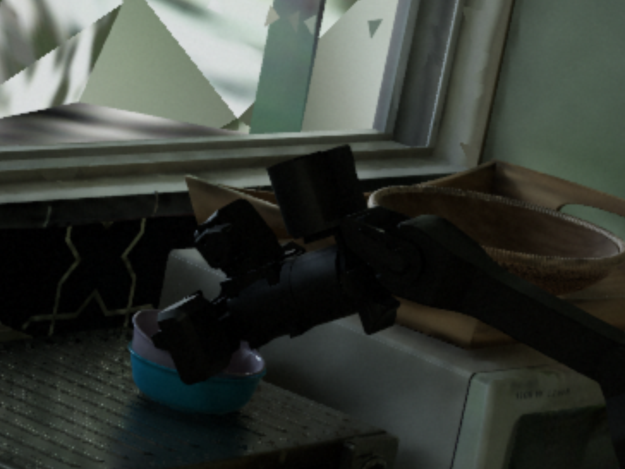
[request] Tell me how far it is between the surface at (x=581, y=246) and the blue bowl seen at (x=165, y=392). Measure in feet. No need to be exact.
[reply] 2
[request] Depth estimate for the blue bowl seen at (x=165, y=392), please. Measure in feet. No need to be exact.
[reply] 9
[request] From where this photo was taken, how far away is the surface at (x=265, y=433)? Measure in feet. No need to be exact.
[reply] 9
